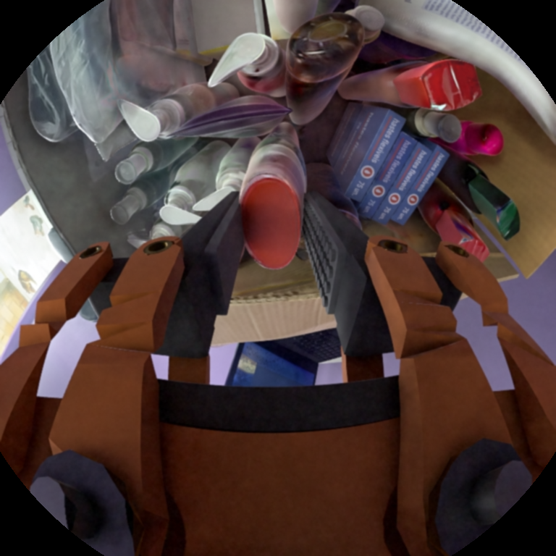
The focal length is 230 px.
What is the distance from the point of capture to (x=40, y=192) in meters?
0.085

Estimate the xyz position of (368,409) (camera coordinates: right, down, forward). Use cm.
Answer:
(0.9, 1.3, 1.9)

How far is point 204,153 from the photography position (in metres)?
0.206

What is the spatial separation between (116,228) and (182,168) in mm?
84

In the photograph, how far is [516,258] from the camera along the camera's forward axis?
0.123m

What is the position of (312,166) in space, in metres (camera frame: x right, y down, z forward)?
(0.044, -0.143, 0.263)

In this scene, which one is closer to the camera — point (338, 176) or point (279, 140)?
point (279, 140)

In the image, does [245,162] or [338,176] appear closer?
[245,162]

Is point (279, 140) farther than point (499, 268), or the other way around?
point (499, 268)

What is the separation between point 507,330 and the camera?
2.0 cm

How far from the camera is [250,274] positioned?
0.560 feet

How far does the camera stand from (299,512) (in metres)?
0.011

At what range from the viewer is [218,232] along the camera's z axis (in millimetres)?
58

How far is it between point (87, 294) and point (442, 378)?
5.3cm

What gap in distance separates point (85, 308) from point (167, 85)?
1.568 m

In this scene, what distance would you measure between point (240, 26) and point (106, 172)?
187 mm

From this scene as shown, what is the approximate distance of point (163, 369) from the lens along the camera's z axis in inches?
33.05
